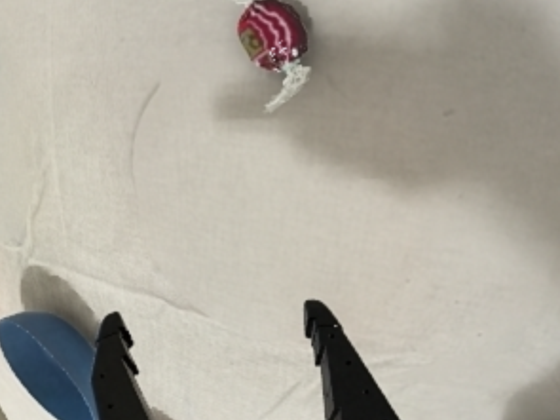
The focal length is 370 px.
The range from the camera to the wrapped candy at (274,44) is 13.4 centimetres.
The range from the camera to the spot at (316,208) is 16.9 centimetres.
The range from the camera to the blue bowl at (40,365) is 29.5 centimetres.
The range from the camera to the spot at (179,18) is 15.7 centimetres.
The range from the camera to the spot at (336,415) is 8.8 centimetres.
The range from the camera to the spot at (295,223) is 17.5 centimetres.
